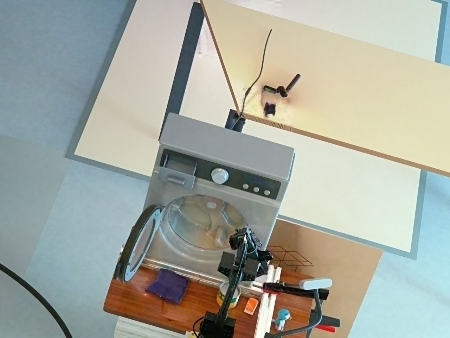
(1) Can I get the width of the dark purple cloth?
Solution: I'd say 0.10 m.
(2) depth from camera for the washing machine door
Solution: 4.15 m from the camera.
